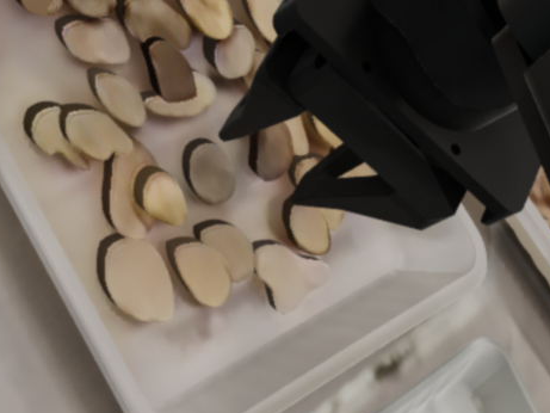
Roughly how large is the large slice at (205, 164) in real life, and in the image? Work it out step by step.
Real size ≈ 2.8 cm
Opposite edges: (193, 139), (223, 201)
Apparent size = sqrt((223 - 193)^2 + (201 - 139)^2) = 69 px
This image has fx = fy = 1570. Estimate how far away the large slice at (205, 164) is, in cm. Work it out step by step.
Depth = focal length * real size / apparent size = 1570 * 2.8 / 69 = 63.7 cm
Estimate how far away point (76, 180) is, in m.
0.558
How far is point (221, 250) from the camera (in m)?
0.580
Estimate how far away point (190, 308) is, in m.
0.565
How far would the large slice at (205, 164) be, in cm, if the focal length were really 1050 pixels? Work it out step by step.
Depth = focal length * real size / apparent size = 1050 * 2.8 / 69 = 42.6 cm
